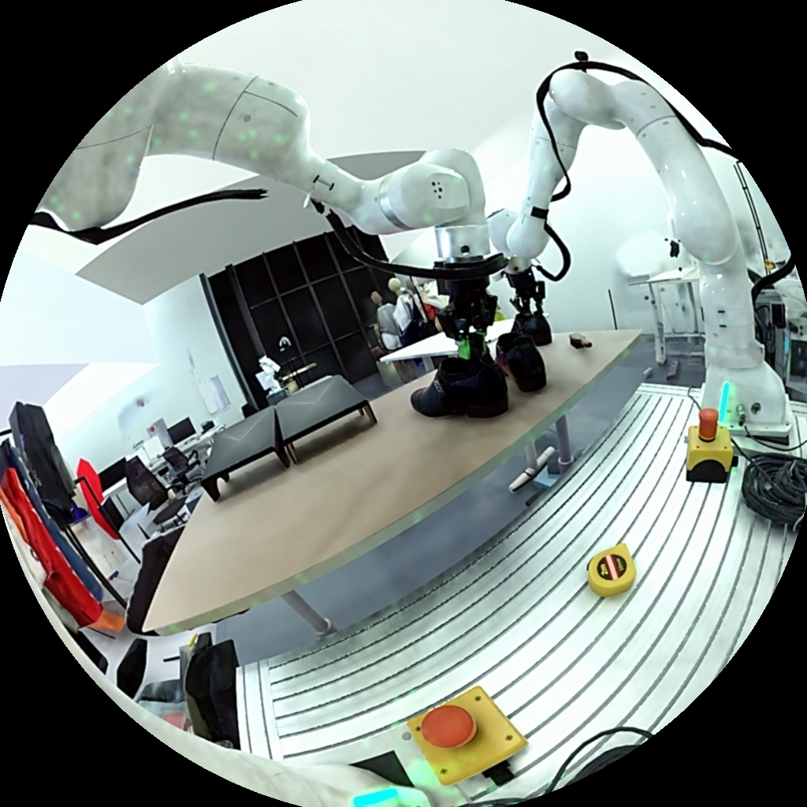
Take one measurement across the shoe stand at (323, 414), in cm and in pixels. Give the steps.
Real size ≈ 21.2 cm
Endpoints: (282, 435), (362, 395)
Apparent size = √((362 - 282)² + (435 - 395)²) = 89 px
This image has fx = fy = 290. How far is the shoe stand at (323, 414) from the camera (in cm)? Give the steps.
Distance = focal length × real size / apparent size = 290 × 21.2 / 89 = 69.1 cm
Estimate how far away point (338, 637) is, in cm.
29.8
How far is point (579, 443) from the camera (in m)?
1.641
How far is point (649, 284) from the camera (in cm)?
119.0
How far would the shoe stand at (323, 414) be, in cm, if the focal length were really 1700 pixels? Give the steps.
Distance = focal length × real size / apparent size = 1700 × 21.2 / 89 = 404.9 cm
